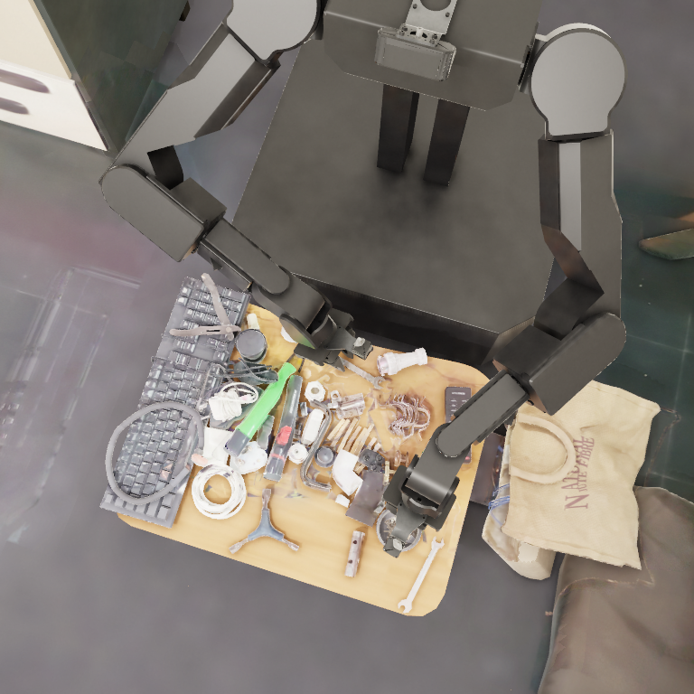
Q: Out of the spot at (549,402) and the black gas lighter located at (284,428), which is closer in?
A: The spot at (549,402).
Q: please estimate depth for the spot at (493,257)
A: 1.50 metres.
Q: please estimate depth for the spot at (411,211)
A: 1.53 metres.
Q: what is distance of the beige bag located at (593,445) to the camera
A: 1.54 metres.
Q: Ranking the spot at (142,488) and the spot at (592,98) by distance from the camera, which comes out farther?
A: The spot at (142,488).
